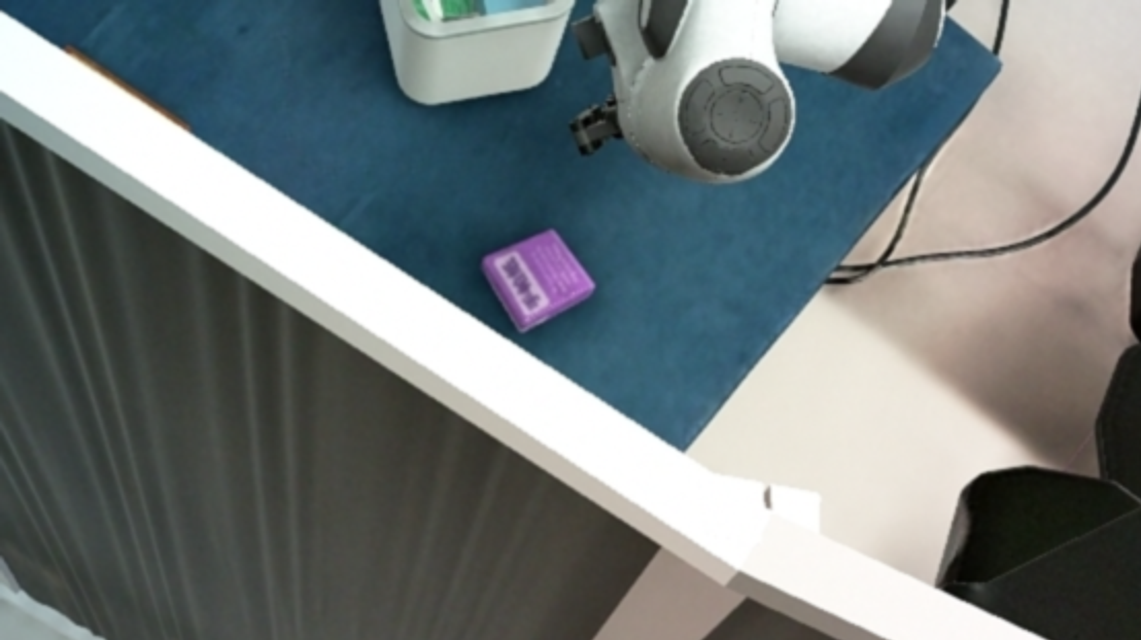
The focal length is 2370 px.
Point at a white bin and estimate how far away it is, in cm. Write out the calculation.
Position in the image: (524, 46)
Edges: (391, 52), (555, 52)
Span in the image = 555 - 391 = 164 px
True span ≈ 13.4 cm
Depth = focal length × true span / span in the image = 2370 × 13.4 / 164 = 193.6 cm
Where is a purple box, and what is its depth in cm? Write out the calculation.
Position in the image: (538, 280)
Edges: (498, 297), (574, 256)
Span in the image = √((574 - 498)² + (297 - 256)²) = 86 px
True span ≈ 7.0 cm
Depth = focal length × true span / span in the image = 2370 × 7.0 / 86 = 192.9 cm
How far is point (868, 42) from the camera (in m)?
1.452
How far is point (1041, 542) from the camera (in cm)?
220.6
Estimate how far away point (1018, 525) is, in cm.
220.7
